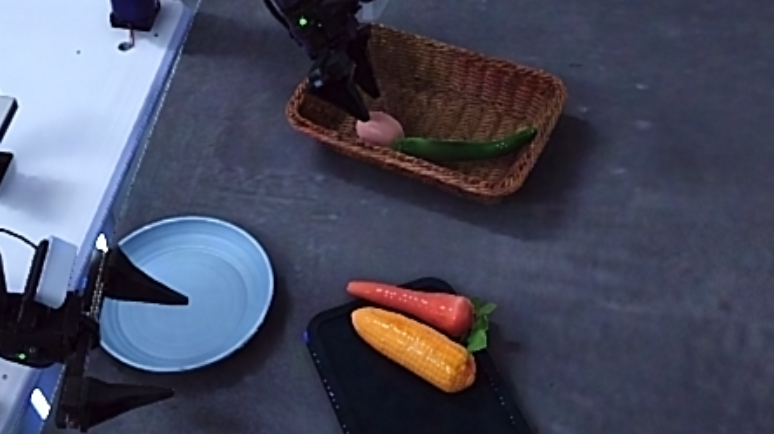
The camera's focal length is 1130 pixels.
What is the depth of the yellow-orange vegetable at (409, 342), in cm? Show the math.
True size: about 13.8 cm
Endpoints: (354, 310), (473, 380)
Size in pixels = sqrt((473 - 354)^2 + (380 - 310)^2) = 138 px
Depth = focal length * true size / size in pixels = 1130 * 13.8 / 138 = 113.0 cm
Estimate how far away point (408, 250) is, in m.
1.24
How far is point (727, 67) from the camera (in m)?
1.39
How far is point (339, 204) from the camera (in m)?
1.29
